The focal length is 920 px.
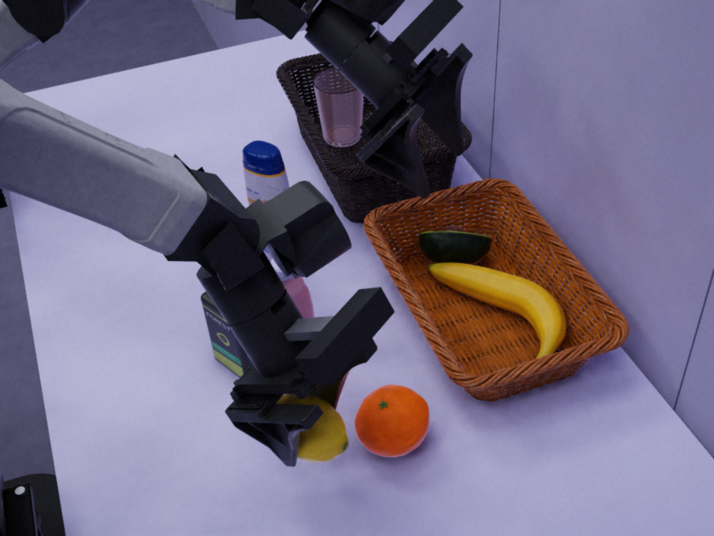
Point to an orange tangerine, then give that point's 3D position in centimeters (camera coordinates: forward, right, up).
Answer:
(390,407), at (87.6, 3.2, -13.2)

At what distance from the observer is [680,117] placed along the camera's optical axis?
0.80m

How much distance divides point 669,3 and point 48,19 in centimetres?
60.8

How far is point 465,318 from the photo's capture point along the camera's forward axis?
1.03 metres

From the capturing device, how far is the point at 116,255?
1.15m

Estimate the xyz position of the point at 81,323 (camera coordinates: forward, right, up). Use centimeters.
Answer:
(106.7, -31.9, -6.4)

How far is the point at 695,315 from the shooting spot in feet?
2.82

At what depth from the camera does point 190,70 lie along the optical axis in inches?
58.56

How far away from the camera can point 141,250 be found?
3.800ft

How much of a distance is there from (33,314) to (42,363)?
84 mm

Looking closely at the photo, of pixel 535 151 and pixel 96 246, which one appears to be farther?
pixel 96 246

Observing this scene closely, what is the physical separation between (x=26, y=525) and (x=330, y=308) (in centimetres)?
40.6

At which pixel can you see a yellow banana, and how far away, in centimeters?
[466, 278], 103.5 centimeters

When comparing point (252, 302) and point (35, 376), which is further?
point (35, 376)

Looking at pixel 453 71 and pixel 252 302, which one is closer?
pixel 252 302

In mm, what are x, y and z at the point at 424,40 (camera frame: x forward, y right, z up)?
(849, 63, 210)

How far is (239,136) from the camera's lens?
1.34m

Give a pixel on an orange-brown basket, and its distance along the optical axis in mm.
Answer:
[533,373], 890 mm

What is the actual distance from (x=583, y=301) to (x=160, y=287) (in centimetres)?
49.4

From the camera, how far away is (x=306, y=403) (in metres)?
0.82
